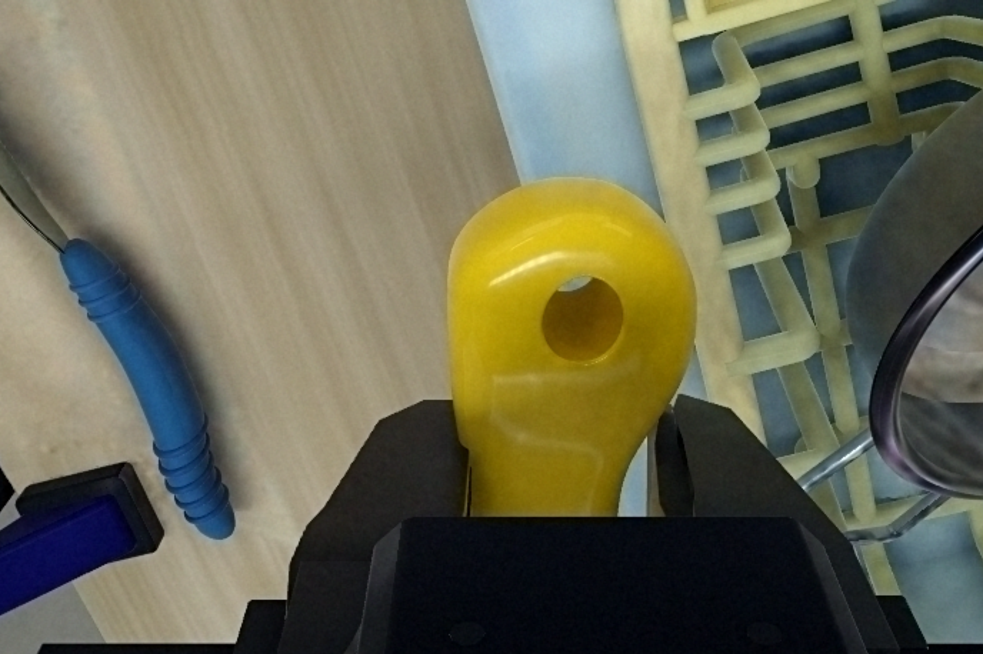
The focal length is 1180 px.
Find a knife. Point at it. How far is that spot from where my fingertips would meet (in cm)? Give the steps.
Where the fingertips would meet: pixel (554, 478), depth ≈ 14.7 cm
Knife: pixel (590, 374), depth ≈ 12.3 cm
Ahead = object depth − fingertip depth = 12.3 − 14.7 = -2.4 cm
Right of the fingertips ≈ 0.3 cm
Down from the fingertips ≈ -1.4 cm
Distance = √(ahead² + right² + down²) = √((-2.4)² + 0.3² + (-1.4)²) = 2.8 cm
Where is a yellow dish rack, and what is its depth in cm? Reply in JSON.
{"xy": [673, 130], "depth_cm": 18.7}
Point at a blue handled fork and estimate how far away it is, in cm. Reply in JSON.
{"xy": [120, 320], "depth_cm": 28.1}
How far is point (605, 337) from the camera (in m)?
0.124
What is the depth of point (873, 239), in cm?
19.3
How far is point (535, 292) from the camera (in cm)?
11.8
